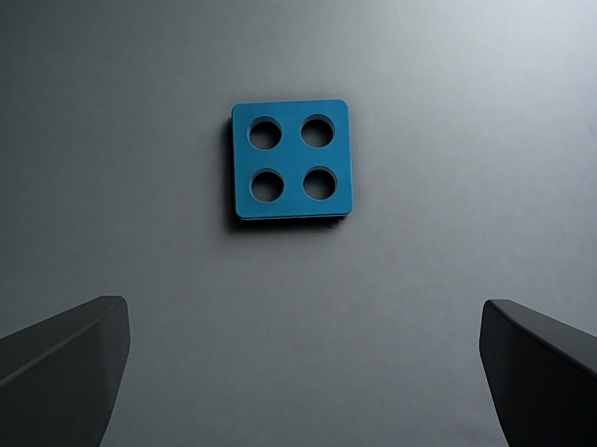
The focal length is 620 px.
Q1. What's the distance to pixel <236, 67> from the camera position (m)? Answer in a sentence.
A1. The distance between the camera and pixel <236, 67> comes out to 0.245 m.

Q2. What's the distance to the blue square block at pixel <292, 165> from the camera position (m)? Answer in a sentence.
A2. The distance between the camera and the blue square block at pixel <292, 165> comes out to 0.233 m.

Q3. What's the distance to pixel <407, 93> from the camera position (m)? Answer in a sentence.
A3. The distance between the camera and pixel <407, 93> comes out to 0.244 m.

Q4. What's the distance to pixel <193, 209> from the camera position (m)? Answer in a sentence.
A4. The distance between the camera and pixel <193, 209> comes out to 0.241 m.

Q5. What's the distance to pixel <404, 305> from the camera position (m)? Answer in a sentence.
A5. The distance between the camera and pixel <404, 305> comes out to 0.239 m.

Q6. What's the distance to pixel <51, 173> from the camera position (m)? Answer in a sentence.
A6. The distance between the camera and pixel <51, 173> comes out to 0.242 m.

